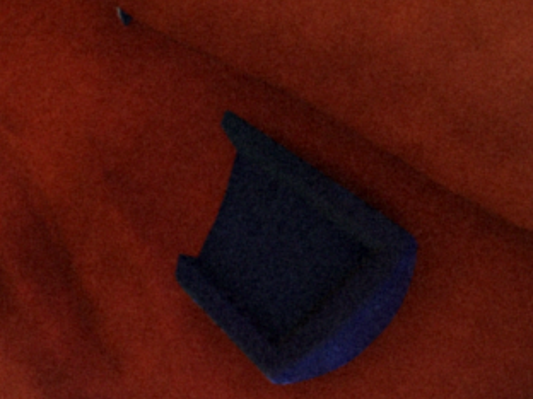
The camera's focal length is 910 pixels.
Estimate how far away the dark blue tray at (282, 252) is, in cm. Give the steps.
Physical size ≈ 5.7 cm
Edges: (227, 334), (332, 180)
Size in pixels = √((332 - 227)² + (334 - 180)²) = 186 px
Distance from the camera = focal length × physical size / size in pixels = 910 × 5.7 / 186 = 27.9 cm
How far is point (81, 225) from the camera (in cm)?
31.3
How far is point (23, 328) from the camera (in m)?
0.319
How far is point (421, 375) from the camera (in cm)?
25.8
